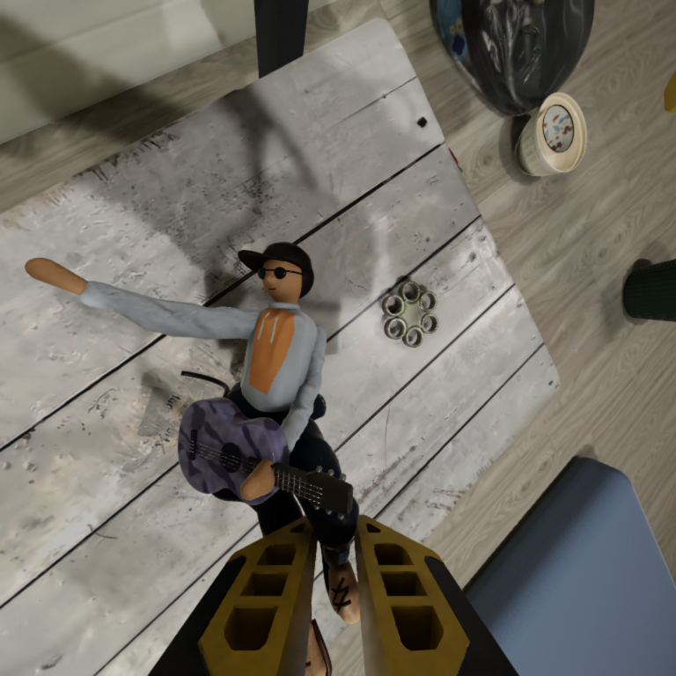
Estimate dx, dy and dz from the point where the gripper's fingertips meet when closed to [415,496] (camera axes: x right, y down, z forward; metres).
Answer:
(0.090, 0.097, 0.153)

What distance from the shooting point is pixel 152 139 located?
16.6cm

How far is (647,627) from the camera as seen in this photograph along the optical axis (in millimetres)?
766

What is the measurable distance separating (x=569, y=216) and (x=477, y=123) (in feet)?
1.406

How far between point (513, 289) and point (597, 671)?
4.340 ft

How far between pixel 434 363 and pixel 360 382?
0.296 ft

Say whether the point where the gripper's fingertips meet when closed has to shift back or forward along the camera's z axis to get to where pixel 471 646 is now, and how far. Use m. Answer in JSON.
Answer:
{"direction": "back", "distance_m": 0.054}

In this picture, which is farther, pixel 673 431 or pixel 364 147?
pixel 673 431

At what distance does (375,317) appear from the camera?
8.88 inches

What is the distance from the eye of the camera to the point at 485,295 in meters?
0.263

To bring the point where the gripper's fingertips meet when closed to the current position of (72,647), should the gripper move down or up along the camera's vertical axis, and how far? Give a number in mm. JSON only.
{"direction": "down", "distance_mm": 156}

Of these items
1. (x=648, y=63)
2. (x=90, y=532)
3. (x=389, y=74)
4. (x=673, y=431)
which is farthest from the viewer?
(x=673, y=431)

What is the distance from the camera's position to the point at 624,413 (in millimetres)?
866

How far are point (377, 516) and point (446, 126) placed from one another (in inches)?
32.86

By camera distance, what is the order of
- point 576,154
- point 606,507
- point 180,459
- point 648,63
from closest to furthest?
point 180,459
point 576,154
point 606,507
point 648,63

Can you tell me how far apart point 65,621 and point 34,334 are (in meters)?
0.222

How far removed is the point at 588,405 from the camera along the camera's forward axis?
2.627 feet

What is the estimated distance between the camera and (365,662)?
71 millimetres

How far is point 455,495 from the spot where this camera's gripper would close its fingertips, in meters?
0.247

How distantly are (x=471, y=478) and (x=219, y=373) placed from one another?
0.315 metres

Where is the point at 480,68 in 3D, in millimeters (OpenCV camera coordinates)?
(343, -651, 536)

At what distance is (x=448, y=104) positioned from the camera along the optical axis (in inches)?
22.14

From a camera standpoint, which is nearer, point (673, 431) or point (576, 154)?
point (576, 154)

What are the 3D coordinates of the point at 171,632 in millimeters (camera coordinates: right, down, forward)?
(-145, 255, 193)

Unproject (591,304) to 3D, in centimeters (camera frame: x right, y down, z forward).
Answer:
(87.4, -11.7, 76.7)

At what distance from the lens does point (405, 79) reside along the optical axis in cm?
21.7

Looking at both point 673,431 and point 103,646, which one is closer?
point 103,646
